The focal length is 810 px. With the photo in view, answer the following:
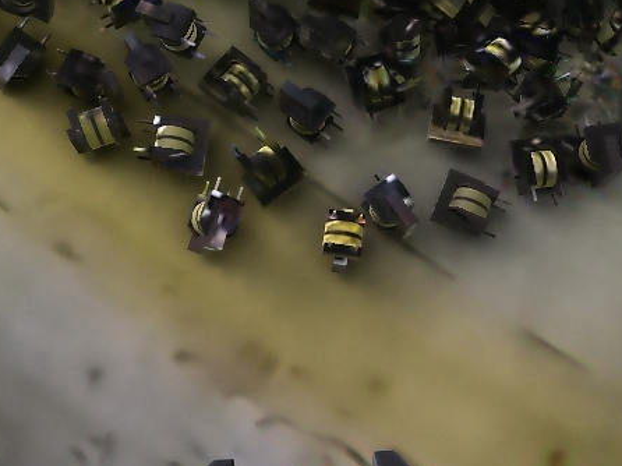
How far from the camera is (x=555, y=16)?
22.3cm

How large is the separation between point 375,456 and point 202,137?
0.436 ft

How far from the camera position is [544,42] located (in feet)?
0.741

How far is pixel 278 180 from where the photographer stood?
220mm

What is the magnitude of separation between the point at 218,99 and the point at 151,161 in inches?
0.99

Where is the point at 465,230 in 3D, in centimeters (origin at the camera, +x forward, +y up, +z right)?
(21.7, 0.1, 4.1)

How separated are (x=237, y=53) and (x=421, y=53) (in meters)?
0.053

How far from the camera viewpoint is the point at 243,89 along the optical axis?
0.730 ft

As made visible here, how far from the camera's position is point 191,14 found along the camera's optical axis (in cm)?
21.3

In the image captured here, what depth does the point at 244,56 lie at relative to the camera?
227 mm

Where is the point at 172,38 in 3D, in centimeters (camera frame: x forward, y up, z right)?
(21.2, 5.1, -3.7)

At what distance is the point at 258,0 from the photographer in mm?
223

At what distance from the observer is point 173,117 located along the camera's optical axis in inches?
8.73
